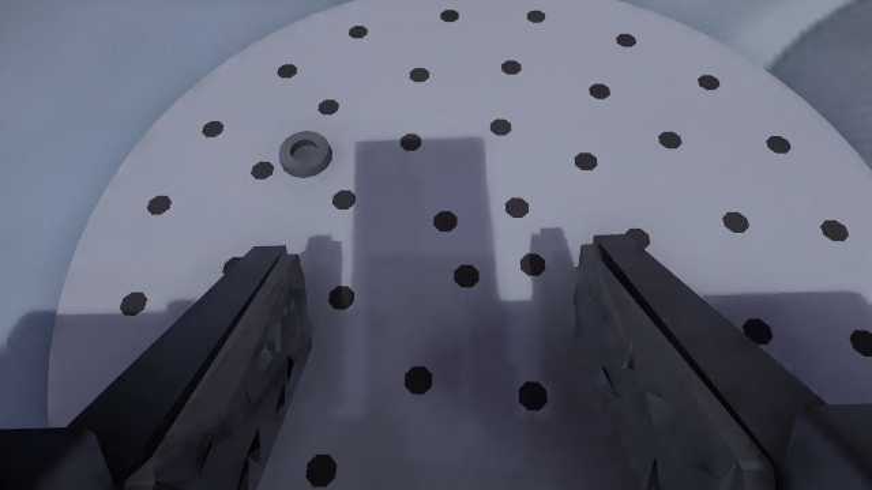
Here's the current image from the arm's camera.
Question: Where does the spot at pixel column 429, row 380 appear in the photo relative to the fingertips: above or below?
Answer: below

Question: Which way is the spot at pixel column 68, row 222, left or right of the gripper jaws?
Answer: left

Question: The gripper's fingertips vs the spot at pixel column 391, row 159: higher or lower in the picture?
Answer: lower

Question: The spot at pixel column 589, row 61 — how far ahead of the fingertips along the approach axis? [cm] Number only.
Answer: 7.0

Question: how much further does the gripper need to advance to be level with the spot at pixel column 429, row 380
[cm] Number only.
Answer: 1.0

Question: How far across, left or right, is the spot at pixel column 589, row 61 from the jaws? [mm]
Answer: 37 to the right

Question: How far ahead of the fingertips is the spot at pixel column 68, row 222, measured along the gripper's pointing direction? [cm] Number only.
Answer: 4.3

